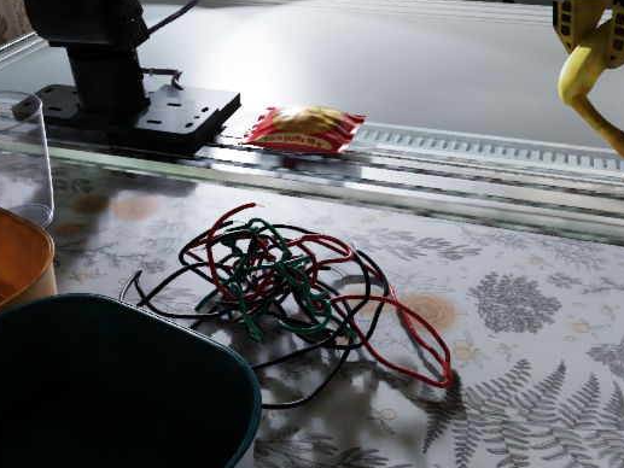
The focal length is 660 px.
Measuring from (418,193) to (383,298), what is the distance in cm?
17.3

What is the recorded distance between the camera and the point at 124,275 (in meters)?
0.476

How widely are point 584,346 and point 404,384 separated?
11.7 cm

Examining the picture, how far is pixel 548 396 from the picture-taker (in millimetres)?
367

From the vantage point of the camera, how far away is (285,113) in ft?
2.048

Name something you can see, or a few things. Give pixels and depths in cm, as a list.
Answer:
- green cable (261, 338): 38.3 cm
- black cable (315, 343): 40.2 cm
- yellow banana (578, 83): 59.7 cm
- red snack bag (310, 130): 60.4 cm
- red cable (394, 302): 40.5 cm

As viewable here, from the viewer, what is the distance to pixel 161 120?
0.629 metres

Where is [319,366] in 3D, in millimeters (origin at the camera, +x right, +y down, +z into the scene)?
(4, 80, 394)

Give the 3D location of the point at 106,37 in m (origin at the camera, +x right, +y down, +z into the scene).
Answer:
(-0.175, -0.167, 0.569)

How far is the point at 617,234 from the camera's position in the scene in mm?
510

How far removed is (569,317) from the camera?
420 mm

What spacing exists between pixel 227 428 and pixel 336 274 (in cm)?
16.2

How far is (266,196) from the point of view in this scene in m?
0.560

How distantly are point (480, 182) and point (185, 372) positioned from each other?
33.3cm

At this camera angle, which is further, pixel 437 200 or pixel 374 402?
pixel 437 200

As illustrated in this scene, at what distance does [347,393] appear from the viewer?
0.375 m

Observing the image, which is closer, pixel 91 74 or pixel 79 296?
pixel 79 296

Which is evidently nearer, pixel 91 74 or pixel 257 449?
pixel 257 449
